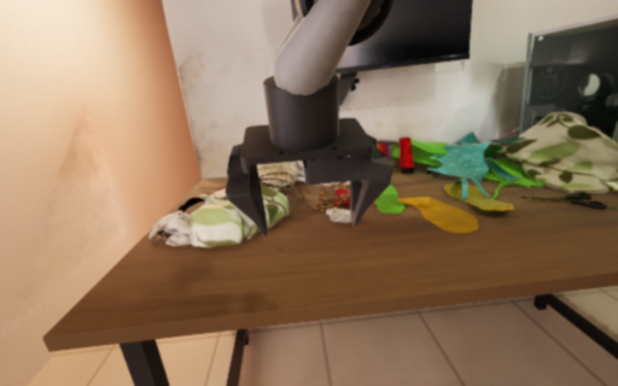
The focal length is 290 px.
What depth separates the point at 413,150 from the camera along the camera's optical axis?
1.036 m

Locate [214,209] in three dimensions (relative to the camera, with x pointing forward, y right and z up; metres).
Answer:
(0.600, -0.199, -0.034)

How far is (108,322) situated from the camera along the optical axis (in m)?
0.393

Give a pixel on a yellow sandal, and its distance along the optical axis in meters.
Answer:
(467,197), 0.722 meters

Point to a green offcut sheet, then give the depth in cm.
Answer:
[491, 151], 95.5 cm

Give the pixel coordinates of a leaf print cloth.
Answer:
(581, 155)

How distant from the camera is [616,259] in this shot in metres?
0.449

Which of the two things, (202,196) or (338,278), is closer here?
(338,278)

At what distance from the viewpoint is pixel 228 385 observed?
98.9 centimetres

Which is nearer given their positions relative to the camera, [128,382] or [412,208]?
[412,208]

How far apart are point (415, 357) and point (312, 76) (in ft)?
4.224

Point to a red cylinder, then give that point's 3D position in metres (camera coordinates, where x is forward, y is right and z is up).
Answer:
(408, 161), at (0.954, 0.332, 0.107)

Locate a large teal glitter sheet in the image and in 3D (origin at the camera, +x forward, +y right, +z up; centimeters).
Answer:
(461, 167), at (88.0, 47.0, 8.0)

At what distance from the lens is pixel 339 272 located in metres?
0.467

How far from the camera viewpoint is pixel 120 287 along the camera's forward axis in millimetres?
467

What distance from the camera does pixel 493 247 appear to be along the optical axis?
505 millimetres

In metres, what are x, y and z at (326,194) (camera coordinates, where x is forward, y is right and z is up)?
(0.824, 0.050, -0.005)

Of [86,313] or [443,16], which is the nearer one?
[86,313]

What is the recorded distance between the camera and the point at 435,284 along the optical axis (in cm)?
42.3

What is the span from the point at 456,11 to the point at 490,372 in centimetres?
125.9

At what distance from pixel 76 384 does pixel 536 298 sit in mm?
2024

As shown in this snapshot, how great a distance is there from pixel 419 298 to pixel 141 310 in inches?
15.65
